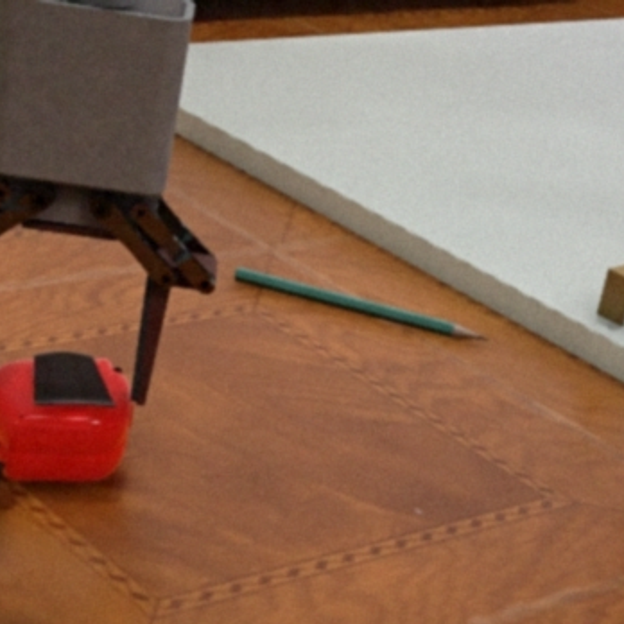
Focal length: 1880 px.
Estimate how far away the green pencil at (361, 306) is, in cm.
115.7
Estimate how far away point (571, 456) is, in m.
1.01
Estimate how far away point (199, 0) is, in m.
1.78
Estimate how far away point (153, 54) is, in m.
0.82
